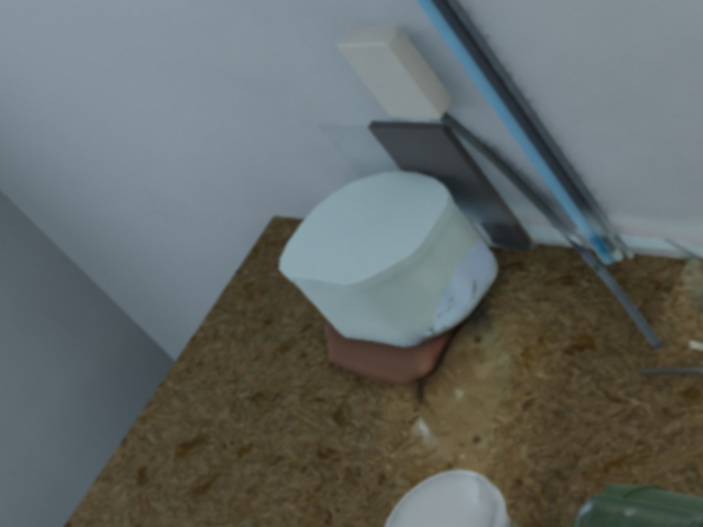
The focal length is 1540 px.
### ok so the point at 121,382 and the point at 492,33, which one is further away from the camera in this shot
the point at 121,382

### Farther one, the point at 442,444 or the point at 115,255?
the point at 115,255

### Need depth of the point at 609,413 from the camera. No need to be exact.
1.6m

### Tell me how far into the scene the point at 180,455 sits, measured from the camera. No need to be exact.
1.9m

